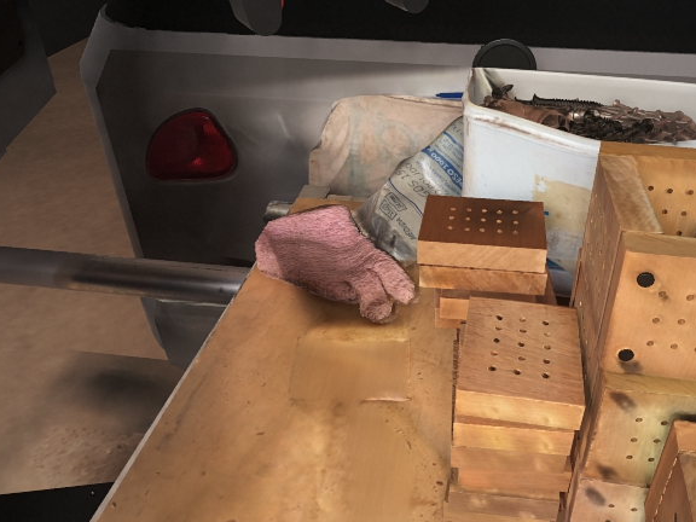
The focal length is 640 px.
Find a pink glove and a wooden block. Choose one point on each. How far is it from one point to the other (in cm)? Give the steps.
Pink glove: pixel (306, 255), depth ≈ 61.7 cm
Wooden block: pixel (522, 351), depth ≈ 37.0 cm
Offset across the image ≈ 17.7 cm
Depth offset = 61.7 − 37.0 = 24.7 cm
Distance = √(offset across the image² + depth offset²) = √(17.7² + 24.7²) = 30.4 cm
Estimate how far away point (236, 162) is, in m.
0.913
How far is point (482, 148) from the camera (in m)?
0.513
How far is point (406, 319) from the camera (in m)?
0.570
